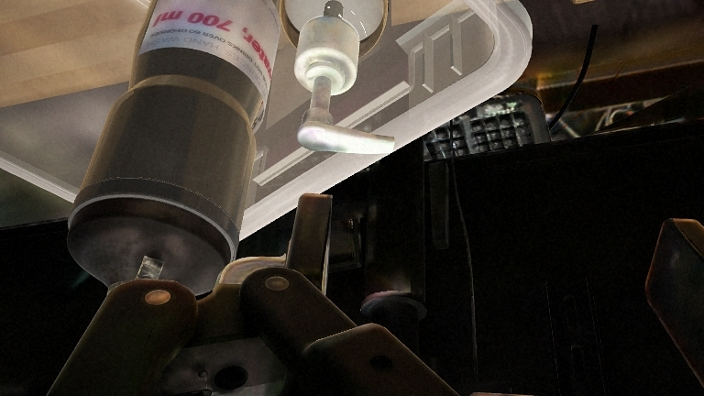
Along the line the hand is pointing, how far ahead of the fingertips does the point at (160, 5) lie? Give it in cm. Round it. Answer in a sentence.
Moving straight along its axis, the tool tip reaches the level of the point at (160, 5) after 20 cm.
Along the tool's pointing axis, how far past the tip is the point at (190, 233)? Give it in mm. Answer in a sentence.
To be level with the point at (190, 233), the gripper must still advance 90 mm.
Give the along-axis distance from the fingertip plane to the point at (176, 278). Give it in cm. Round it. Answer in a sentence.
In the gripper's forward direction, the gap from the tips to the point at (176, 278) measures 9 cm.
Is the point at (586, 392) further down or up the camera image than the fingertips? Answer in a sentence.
In the camera image, the point at (586, 392) appears further down.
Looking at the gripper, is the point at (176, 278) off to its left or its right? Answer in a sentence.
In this image, the point at (176, 278) sits on the gripper's left.
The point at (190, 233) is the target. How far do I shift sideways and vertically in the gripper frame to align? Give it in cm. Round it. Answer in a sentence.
In gripper coordinates, pointing the fingers straight at the point at (190, 233) calls for a shift of 10 cm to the left and 5 cm down.
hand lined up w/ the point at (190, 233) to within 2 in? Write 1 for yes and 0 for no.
0
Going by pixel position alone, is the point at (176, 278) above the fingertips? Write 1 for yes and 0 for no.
0.
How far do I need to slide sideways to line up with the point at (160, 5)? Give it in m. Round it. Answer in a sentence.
To be in line with the point at (160, 5), the fingertips should slide 0.13 m to the left.
